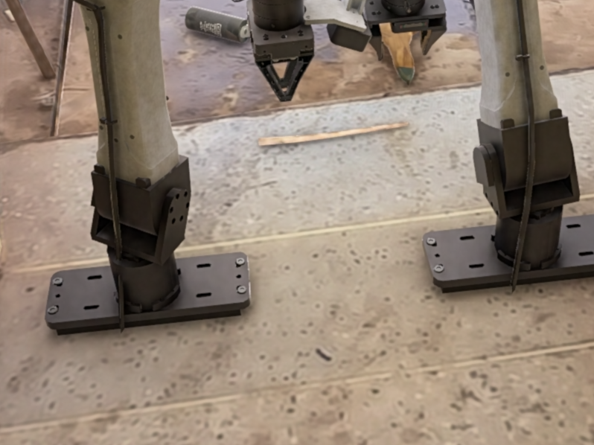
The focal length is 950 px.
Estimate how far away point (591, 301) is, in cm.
92.4
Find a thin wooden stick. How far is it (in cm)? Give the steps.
Position in the image: (279, 141)
Edge pixels: (258, 142), (404, 126)
Apparent span = √((404 − 258)² + (142 − 126)²) = 147 px
Real span ≈ 17.8 cm
Distance = focal length × real span ÷ apparent span = 950 × 17.8 ÷ 147 = 115.0 cm
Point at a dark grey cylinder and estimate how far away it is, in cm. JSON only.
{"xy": [217, 28], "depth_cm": 135.0}
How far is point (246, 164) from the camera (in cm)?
112.7
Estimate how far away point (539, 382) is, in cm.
85.3
